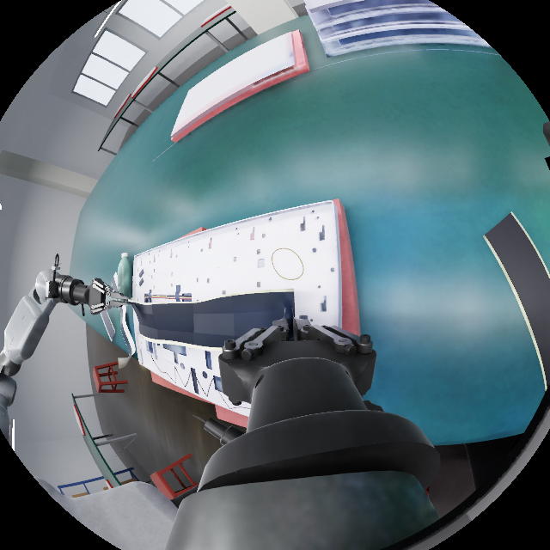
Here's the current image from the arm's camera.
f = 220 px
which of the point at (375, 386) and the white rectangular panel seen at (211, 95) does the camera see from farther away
the white rectangular panel seen at (211, 95)
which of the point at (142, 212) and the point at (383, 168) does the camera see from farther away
the point at (142, 212)
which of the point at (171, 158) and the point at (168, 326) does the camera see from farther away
the point at (171, 158)
